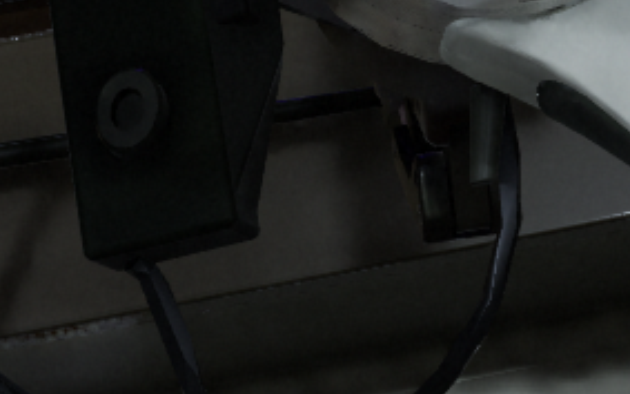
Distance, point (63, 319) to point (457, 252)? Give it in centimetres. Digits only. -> 12.3
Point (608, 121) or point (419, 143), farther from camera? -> point (419, 143)
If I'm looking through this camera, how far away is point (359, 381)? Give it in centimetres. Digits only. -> 92.8
